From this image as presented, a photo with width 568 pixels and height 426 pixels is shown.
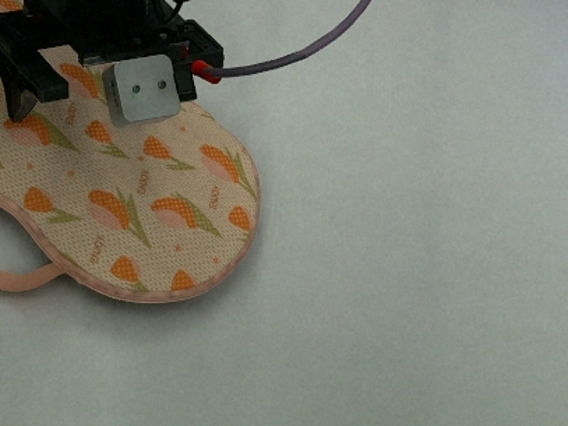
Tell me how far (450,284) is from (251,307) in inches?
6.38

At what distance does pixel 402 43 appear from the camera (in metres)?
1.991

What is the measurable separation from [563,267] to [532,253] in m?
0.026

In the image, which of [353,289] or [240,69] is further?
[353,289]

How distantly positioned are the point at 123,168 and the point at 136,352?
0.437 ft

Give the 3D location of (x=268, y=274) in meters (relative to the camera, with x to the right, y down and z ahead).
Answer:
(-0.011, 0.045, 1.853)

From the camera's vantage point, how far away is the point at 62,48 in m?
1.842

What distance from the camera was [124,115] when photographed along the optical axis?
164.5 cm

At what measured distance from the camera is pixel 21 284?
5.829ft

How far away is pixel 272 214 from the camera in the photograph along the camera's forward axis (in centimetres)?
187.9

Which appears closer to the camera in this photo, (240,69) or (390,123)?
(240,69)

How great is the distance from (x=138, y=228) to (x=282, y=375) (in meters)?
0.151

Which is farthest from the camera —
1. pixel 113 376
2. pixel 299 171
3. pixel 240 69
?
pixel 299 171

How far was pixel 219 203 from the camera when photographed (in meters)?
1.818

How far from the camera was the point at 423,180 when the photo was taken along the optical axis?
1934 mm

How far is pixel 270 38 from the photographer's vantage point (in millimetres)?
1956

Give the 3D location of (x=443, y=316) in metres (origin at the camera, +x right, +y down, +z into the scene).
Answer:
(0.120, 0.078, 1.880)

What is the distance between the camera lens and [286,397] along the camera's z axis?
1.808 metres

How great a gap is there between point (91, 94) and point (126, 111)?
185 millimetres

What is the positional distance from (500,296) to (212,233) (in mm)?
243

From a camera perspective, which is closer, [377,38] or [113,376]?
[113,376]

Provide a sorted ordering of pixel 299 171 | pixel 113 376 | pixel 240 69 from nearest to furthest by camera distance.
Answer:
pixel 240 69, pixel 113 376, pixel 299 171

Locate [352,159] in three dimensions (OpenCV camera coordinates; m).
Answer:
(0.053, -0.041, 1.924)
